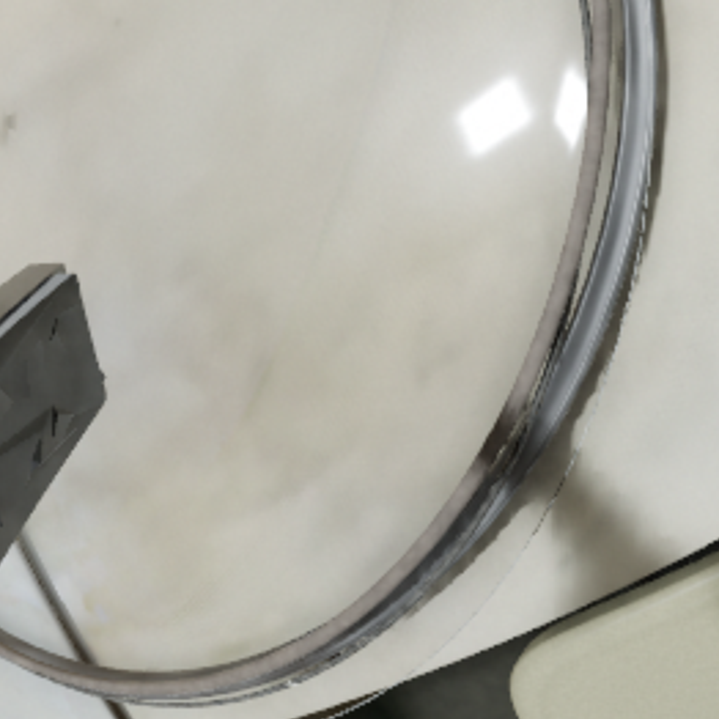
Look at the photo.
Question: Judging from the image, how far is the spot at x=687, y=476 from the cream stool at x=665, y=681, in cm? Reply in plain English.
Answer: Measured point to point, the spot at x=687, y=476 and the cream stool at x=665, y=681 are 45.0 cm apart.

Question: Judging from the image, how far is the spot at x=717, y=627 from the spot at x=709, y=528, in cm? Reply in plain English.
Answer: Measured point to point, the spot at x=717, y=627 and the spot at x=709, y=528 are 41.4 cm apart.

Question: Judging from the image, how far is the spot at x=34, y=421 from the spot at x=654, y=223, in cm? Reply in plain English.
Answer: Measured point to point, the spot at x=34, y=421 and the spot at x=654, y=223 are 13.6 cm apart.

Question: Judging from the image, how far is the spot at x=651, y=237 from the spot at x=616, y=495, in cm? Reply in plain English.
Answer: Measured point to point, the spot at x=651, y=237 and the spot at x=616, y=495 are 6.1 cm apart.

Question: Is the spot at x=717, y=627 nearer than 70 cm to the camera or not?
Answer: Yes

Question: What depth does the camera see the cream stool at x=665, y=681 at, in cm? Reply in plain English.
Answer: The distance between the lens and the cream stool at x=665, y=681 is 50.7 cm.

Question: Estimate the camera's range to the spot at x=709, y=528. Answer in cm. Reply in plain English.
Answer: By my estimate, the spot at x=709, y=528 is 15.5 cm from the camera.

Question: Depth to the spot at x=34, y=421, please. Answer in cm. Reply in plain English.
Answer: Relative to the camera, the spot at x=34, y=421 sits at a depth of 6.2 cm.

